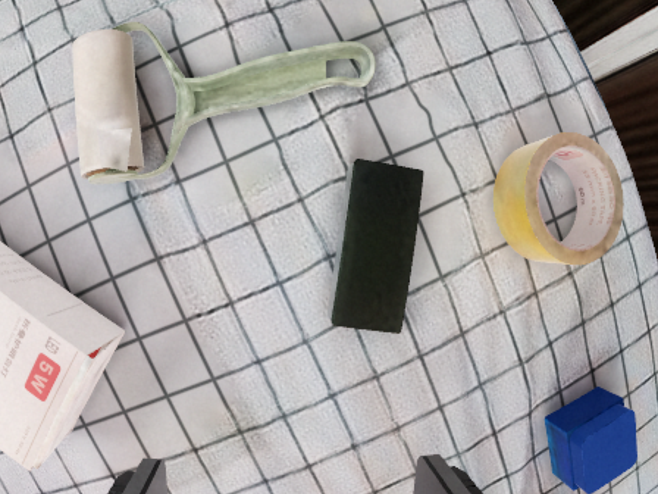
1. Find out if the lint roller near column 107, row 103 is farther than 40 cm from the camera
no
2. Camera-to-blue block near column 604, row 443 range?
approximately 30.7 cm
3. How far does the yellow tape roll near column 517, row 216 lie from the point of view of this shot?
approximately 31.1 cm
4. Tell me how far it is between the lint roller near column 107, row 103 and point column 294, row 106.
approximately 13.2 cm
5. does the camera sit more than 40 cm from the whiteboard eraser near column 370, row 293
no
